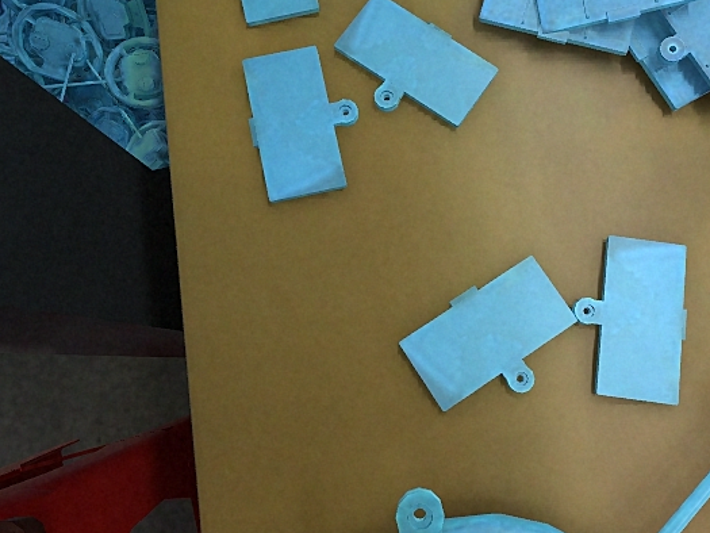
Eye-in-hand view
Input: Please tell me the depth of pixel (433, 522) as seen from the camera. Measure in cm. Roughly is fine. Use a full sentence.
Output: Pixel (433, 522) appears at a camera distance of 7 centimetres.
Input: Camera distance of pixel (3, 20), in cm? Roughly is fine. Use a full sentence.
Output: The distance from the camera to pixel (3, 20) is 95 centimetres.
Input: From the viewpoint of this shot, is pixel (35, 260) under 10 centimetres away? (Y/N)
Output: N
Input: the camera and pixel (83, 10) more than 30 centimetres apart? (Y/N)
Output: Y
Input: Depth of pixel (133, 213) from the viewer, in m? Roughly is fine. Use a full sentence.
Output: Pixel (133, 213) appears at a camera distance of 0.38 metres.
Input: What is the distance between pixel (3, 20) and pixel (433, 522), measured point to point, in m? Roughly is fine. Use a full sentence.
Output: As the crow flies, pixel (3, 20) to pixel (433, 522) is 1.19 metres.
